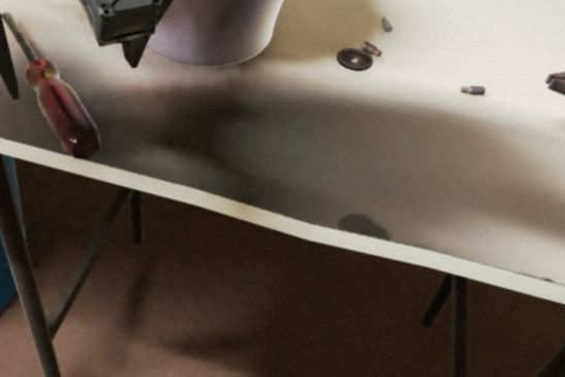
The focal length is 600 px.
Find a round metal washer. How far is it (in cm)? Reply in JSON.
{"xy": [361, 55], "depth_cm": 51.3}
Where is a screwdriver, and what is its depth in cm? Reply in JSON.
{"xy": [76, 125], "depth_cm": 38.7}
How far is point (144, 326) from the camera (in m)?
1.244
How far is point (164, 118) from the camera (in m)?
0.441
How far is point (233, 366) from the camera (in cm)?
119.4
